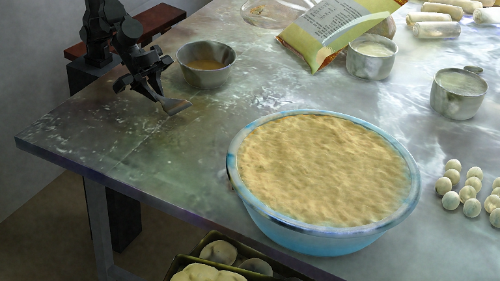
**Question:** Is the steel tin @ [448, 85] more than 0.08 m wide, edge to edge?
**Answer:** Yes

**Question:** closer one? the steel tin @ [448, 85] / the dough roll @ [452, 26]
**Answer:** steel tin

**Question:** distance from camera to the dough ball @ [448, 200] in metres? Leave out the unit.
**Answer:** 1.4

